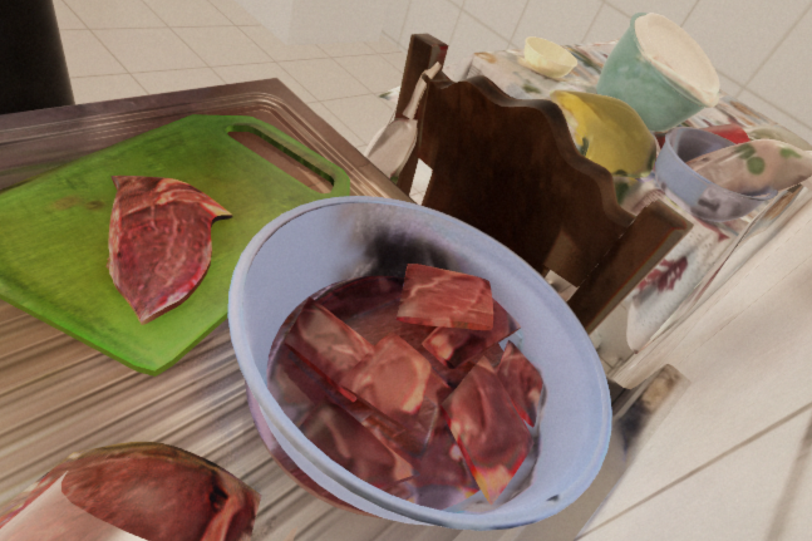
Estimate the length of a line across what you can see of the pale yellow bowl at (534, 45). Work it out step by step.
Actual size ≈ 12.9 cm
Edges: (524, 46), (570, 69)
Apparent size = sqrt((570 - 524)^2 + (69 - 46)^2) = 51 px
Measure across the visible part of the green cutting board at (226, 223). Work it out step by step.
Actual size ≈ 29.9 cm
Edges: (16, 307), (347, 175)
Apparent size = sqrt((347 - 16)^2 + (307 - 175)^2) = 356 px
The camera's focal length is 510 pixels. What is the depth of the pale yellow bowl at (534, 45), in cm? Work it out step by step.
Depth = focal length * actual size / apparent size = 510 * 12.9 / 51 = 129.0 cm
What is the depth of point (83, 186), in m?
0.41
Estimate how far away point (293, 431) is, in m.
0.24
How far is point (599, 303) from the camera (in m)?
0.56
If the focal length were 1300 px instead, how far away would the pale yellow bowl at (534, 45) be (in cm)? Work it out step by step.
Depth = focal length * actual size / apparent size = 1300 * 12.9 / 51 = 328.8 cm
